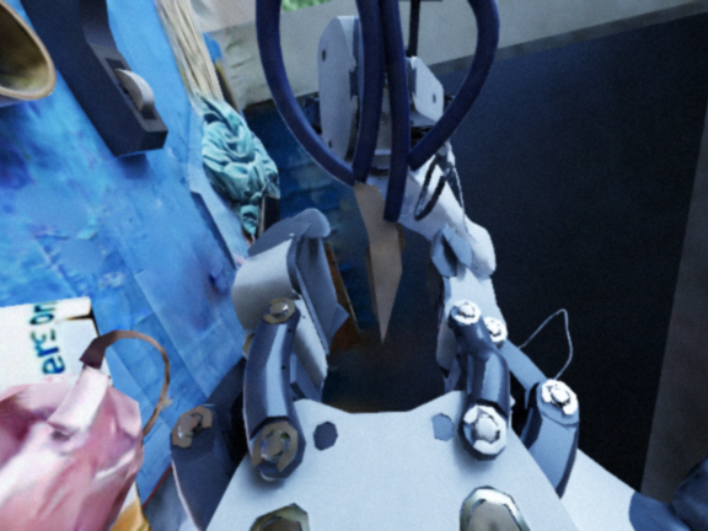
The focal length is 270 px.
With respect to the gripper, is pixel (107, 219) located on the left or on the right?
Left
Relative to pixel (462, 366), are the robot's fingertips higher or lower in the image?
Higher
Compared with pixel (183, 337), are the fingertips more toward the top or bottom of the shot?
Top
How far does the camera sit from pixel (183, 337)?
Approximately 37.6 centimetres
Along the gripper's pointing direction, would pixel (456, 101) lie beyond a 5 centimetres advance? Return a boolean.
False
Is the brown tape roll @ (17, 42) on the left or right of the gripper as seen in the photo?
Left
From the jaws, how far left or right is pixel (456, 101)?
Right by 3.4 centimetres
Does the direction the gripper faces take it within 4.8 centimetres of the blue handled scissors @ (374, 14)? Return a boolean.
False
